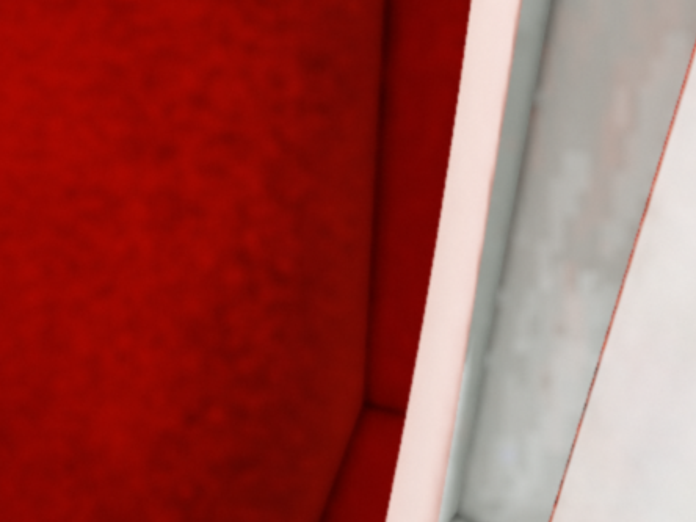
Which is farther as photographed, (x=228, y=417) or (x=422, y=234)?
(x=422, y=234)

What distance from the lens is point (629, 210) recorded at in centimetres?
33.3

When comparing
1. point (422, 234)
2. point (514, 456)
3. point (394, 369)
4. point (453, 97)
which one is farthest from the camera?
point (514, 456)

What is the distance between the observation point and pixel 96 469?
8.1cm

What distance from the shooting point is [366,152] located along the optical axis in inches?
8.37

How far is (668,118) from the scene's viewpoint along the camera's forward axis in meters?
0.303

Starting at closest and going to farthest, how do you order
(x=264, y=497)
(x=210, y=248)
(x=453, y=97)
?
(x=210, y=248) < (x=264, y=497) < (x=453, y=97)

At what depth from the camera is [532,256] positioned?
0.382 m

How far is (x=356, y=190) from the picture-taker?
0.683 feet

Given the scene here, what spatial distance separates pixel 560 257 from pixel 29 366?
0.350 m

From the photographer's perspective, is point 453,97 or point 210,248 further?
point 453,97

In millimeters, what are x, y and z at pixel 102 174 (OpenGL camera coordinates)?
(-31, 11, -71)

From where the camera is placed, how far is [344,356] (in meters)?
0.235

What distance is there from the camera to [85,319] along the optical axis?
0.073 meters

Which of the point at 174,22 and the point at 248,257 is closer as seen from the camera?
the point at 174,22

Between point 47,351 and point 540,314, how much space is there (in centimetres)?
36.8

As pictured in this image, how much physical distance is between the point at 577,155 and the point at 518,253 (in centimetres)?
7.6

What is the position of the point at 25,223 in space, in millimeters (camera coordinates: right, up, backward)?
(-35, 4, -60)

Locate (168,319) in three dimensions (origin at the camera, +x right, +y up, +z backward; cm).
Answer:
(-3.0, -0.9, -9.3)

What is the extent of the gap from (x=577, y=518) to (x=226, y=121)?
0.102 m

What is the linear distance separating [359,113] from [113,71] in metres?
0.132

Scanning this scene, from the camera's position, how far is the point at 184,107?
0.087 m

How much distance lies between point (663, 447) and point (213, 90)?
0.314 feet
